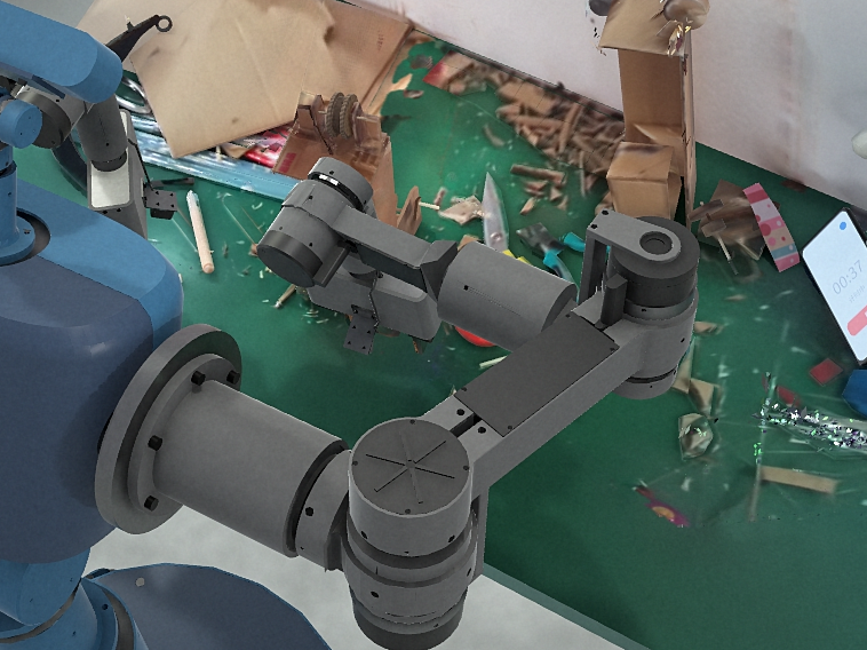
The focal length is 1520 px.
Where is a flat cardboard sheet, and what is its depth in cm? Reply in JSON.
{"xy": [215, 66], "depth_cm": 195.0}
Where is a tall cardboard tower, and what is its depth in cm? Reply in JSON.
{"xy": [655, 57], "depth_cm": 164.2}
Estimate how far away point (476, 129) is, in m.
1.871
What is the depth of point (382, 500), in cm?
100.7
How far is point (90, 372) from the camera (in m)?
1.095
